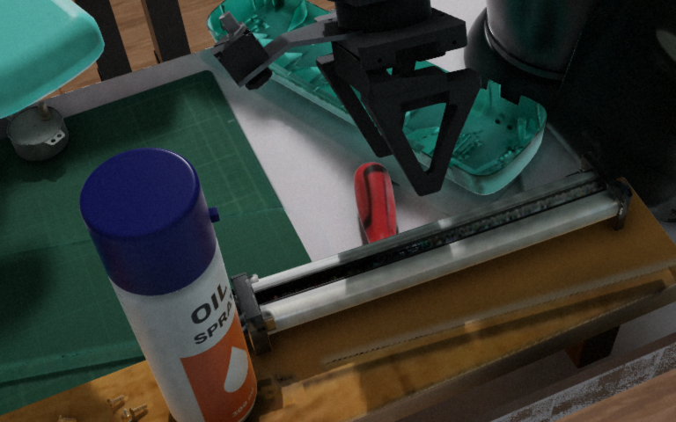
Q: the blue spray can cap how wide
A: Width-wise, the blue spray can cap comes in at 55 millimeters.
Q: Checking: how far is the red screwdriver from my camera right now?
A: From the look of it, the red screwdriver is 728 millimeters from the camera.
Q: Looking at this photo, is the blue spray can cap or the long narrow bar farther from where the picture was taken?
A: Comparing the long narrow bar and the blue spray can cap, the more distant object is the long narrow bar.
